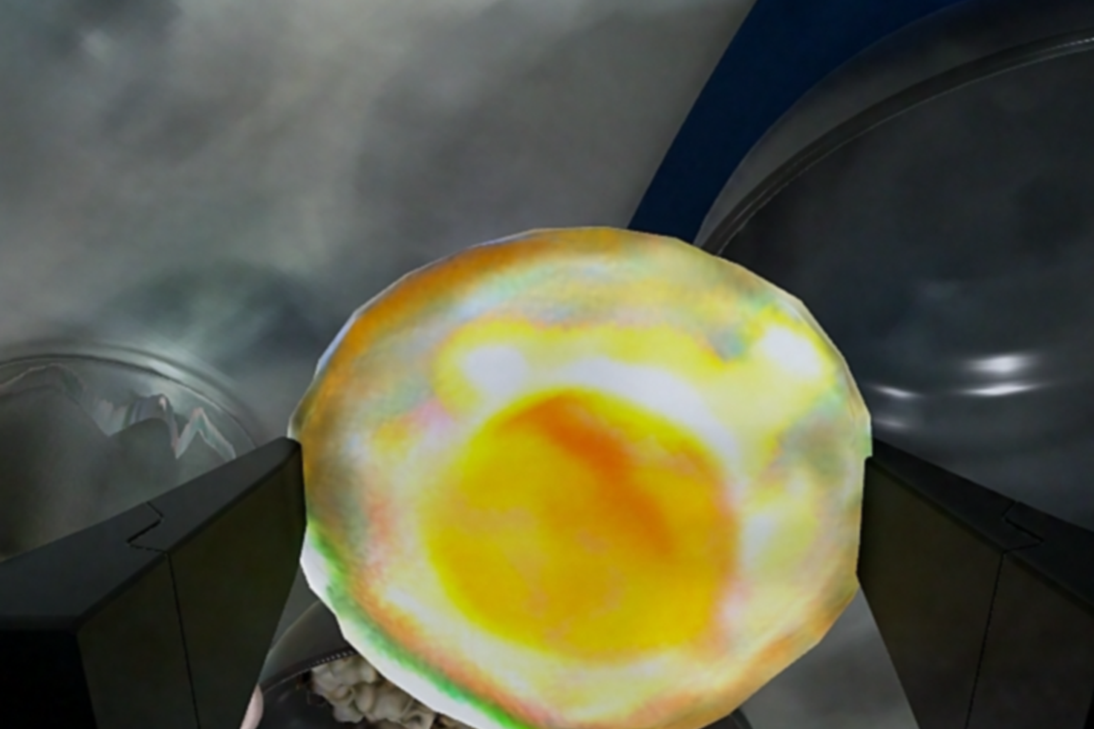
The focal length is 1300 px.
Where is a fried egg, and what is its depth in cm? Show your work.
Location: (566, 516)
Edges: (303, 460), (861, 512)
Size in pixels = √((861 − 303)² + (512 − 460)²) = 560 px
Real size ≈ 7.8 cm
Depth = focal length × real size / size in pixels = 1300 × 7.8 / 560 = 18.1 cm
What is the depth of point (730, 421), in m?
0.173
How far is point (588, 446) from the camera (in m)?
0.175
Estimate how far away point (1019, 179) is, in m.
0.346
